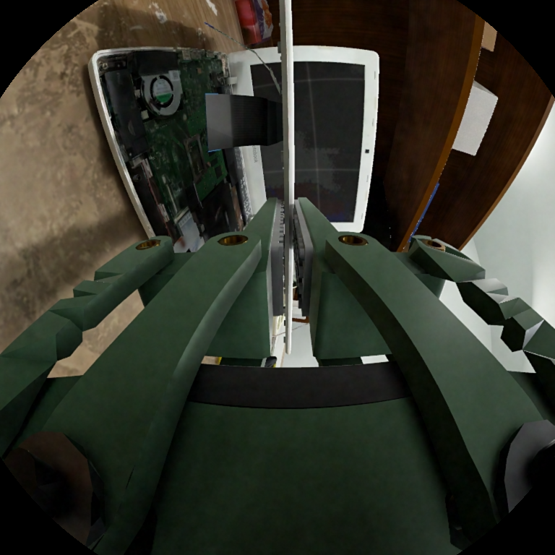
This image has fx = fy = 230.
distance between the point at x=68, y=136 and the point at x=341, y=51 (centimeters) ... 29.8
true distance the point at x=255, y=90 to the point at x=351, y=169 (centimeters) ... 17.7
the point at x=257, y=153 / the point at x=128, y=103 distance (centimeters) ... 21.1
the point at x=341, y=51 depth (from camera) (centimeters) ... 17.3
